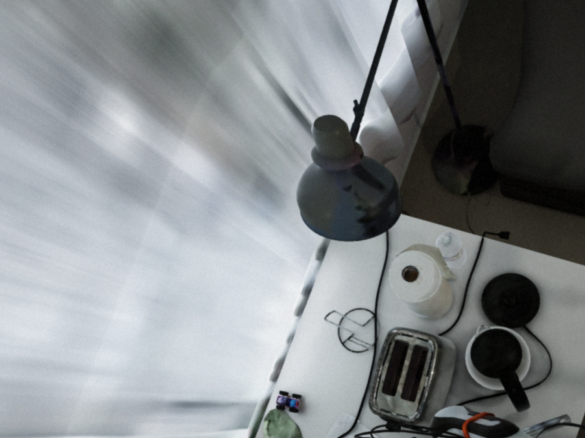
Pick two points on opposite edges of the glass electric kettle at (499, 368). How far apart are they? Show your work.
Real size ~ 14.4 cm
Endpoints: (467, 368), (528, 368)
Size in pixels = 528 - 467 = 61 px
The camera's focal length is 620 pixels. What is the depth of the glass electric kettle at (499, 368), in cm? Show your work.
Depth = focal length * real size / size in pixels = 620 * 14.4 / 61 = 146.4 cm
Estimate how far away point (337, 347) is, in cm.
174.9
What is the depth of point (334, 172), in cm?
116.0
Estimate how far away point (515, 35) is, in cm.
251.8
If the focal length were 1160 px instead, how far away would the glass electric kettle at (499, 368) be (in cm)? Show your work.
Depth = focal length * real size / size in pixels = 1160 * 14.4 / 61 = 273.8 cm
